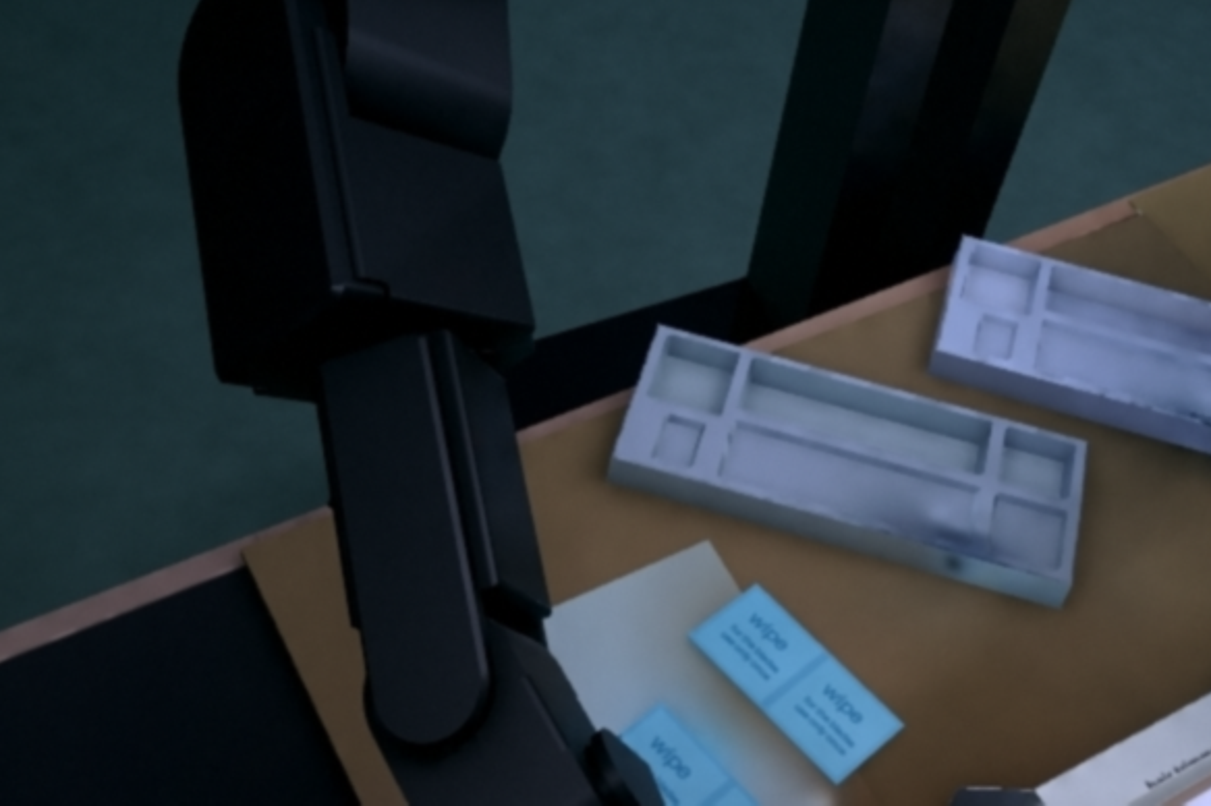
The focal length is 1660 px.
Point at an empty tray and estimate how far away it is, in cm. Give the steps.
Position in the image: (838, 452)
Edges: (630, 401), (1077, 526)
Span in the image = √((1077 − 630)² + (526 − 401)²) = 464 px
Actual span ≈ 25.0 cm
Depth = focal length × actual span / span in the image = 1660 × 25.0 / 464 = 89.4 cm
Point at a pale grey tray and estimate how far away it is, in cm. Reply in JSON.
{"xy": [1060, 332], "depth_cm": 98.1}
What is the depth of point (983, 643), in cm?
86.1
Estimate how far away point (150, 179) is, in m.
2.01
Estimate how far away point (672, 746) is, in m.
0.80
